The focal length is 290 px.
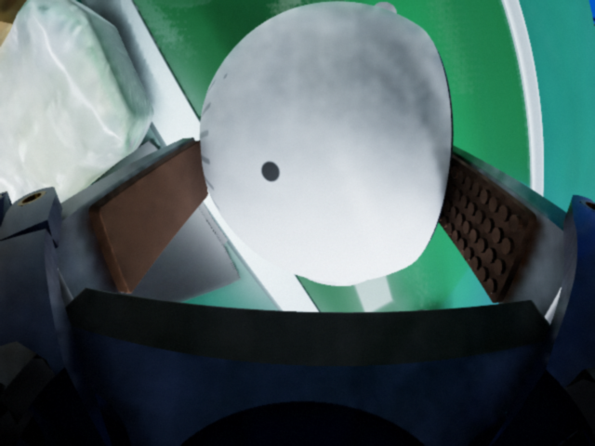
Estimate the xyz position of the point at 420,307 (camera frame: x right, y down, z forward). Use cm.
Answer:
(19.3, 13.2, 41.0)

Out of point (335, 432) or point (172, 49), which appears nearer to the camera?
point (335, 432)

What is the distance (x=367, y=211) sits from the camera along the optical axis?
66 millimetres

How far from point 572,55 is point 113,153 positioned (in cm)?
67.9

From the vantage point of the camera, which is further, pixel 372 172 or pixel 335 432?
pixel 372 172

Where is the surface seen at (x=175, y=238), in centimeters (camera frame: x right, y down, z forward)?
(-11.8, 1.5, 26.0)

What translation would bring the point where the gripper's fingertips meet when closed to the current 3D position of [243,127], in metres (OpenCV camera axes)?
(-0.019, 0.000, -0.034)

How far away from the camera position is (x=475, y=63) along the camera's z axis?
260 millimetres

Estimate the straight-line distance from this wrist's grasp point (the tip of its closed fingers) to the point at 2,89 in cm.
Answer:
23.0

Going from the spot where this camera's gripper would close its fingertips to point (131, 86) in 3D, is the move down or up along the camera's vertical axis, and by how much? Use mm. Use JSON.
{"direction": "up", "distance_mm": 76}

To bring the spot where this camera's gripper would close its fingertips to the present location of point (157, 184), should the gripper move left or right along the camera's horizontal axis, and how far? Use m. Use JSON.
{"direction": "left", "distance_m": 0.039}

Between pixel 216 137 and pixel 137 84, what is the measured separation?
174 millimetres

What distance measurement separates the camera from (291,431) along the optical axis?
1.7cm

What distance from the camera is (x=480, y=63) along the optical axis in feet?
0.857

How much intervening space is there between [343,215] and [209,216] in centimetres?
21.6

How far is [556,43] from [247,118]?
551mm

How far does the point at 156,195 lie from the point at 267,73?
0.130 feet

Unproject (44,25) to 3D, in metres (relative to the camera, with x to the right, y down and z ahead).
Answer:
(-0.156, -0.122, 0.096)

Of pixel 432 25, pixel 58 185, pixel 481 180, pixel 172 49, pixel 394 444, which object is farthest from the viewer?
pixel 432 25

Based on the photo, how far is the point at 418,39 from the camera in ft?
0.204

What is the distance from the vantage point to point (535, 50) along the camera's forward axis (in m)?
0.266

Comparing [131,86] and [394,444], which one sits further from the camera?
[131,86]

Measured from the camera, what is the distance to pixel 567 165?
382 mm

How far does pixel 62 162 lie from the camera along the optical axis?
15.1cm

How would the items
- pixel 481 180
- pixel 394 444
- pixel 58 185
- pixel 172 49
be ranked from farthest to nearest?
pixel 172 49 > pixel 58 185 > pixel 481 180 > pixel 394 444

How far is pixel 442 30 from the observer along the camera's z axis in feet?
0.775

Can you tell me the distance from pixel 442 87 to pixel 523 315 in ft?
0.203
